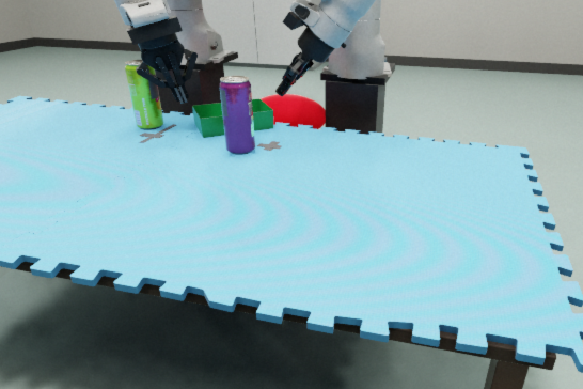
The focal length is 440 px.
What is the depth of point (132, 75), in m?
0.918
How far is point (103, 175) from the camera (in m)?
0.767
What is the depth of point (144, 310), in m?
1.037
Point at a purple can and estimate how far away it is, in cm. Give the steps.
Position in the image: (241, 139)
Edge pixels: (234, 75), (241, 154)
Apparent size = √((241 − 234)² + (154 − 75)²) = 79 px
True size ≈ 15.3 cm
Depth = focal length × true size ÷ apparent size = 440 × 15.3 ÷ 79 = 85.2 cm
